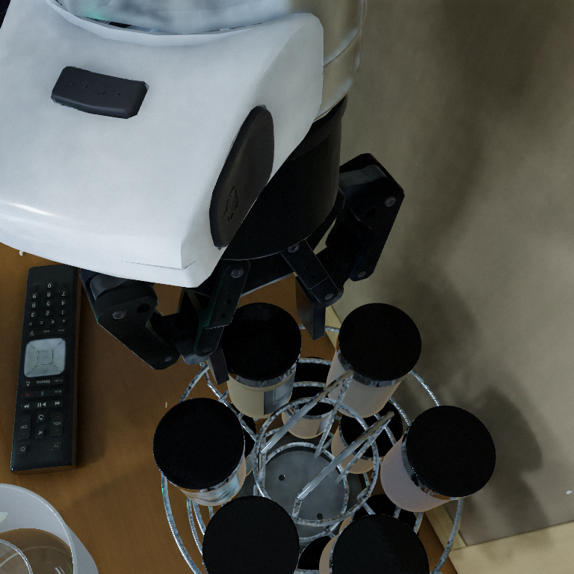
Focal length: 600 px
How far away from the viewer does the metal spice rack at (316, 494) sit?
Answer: 49.9 cm
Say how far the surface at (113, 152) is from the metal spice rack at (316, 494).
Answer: 43.0 cm
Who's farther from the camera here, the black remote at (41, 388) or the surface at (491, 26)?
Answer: The black remote at (41, 388)
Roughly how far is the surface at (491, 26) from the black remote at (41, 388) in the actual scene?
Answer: 44.4 cm
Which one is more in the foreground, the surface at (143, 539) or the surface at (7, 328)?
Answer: The surface at (143, 539)
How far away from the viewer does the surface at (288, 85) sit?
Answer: 13.8 cm
